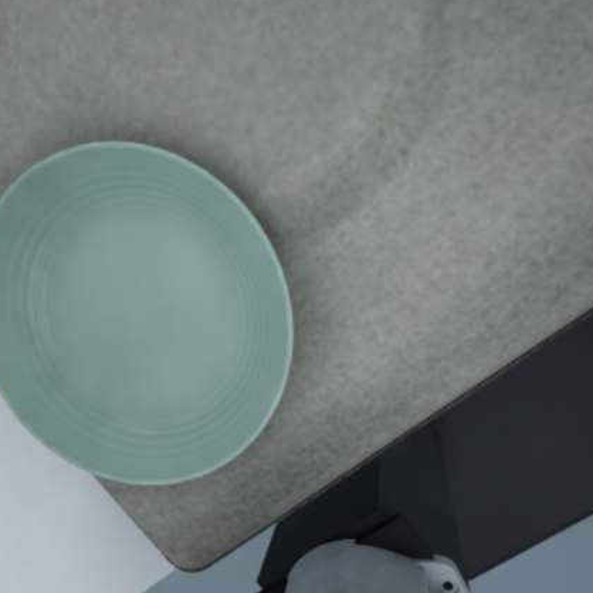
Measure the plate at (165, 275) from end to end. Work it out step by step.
Real size ~ 19.5 cm
Edge pixels: (7, 188), (256, 437)
Size in the image = sqrt((256 - 7)**2 + (437 - 188)**2) = 352 px
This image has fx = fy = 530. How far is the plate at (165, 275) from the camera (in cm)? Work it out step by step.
Distance from the camera = focal length * real size / size in the image = 530 * 19.5 / 352 = 29.4 cm
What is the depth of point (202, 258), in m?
0.304
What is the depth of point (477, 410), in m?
0.794
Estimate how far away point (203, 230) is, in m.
0.299
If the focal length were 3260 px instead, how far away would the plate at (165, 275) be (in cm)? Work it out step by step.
Distance from the camera = focal length * real size / size in the image = 3260 * 19.5 / 352 = 180.6 cm
